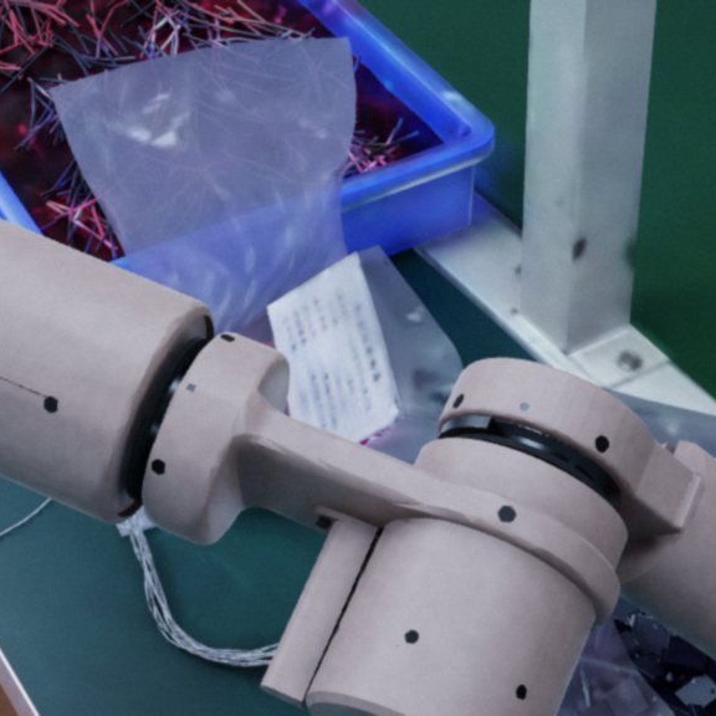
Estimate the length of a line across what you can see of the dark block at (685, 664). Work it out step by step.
Actual size ≈ 1.8 cm
Opposite edges: (660, 660), (708, 669)
Size in the image = sqrt((708 - 660)^2 + (669 - 660)^2) = 49 px
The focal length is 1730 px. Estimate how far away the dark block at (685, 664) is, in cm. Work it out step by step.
Distance = focal length * actual size / size in the image = 1730 * 1.8 / 49 = 63.6 cm
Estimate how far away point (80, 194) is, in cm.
87.9
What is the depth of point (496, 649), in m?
0.42
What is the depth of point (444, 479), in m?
0.44
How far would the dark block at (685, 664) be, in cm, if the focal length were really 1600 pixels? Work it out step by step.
Distance = focal length * actual size / size in the image = 1600 * 1.8 / 49 = 58.8 cm
